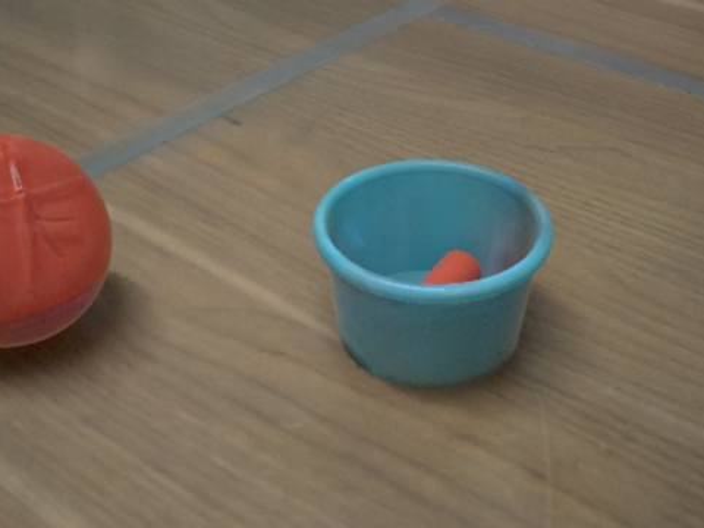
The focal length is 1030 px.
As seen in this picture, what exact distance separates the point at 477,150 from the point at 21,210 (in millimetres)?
208

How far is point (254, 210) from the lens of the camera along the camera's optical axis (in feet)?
1.324

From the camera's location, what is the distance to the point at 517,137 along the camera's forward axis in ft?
1.474

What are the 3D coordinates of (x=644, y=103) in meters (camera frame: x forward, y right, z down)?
(0.474, 0.136, -0.075)

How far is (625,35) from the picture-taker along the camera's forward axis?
0.536 m

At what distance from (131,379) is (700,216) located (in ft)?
0.737

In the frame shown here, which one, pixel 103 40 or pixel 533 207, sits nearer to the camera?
pixel 533 207

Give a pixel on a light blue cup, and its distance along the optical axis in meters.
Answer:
(374, 248), 0.354 meters

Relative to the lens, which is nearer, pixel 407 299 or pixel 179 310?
pixel 407 299

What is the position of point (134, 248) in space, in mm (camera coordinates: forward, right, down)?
(384, -81, -6)

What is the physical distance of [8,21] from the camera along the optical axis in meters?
0.557

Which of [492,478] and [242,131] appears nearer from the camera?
[492,478]

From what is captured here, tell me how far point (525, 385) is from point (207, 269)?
12.4 centimetres

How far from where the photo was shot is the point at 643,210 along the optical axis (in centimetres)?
40.1

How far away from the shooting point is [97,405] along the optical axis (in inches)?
12.45

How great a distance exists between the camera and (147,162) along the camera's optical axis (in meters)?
0.435

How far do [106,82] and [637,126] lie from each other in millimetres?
250

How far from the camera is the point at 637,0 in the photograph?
22.65 inches

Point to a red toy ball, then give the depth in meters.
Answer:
[35,260], 0.301 meters
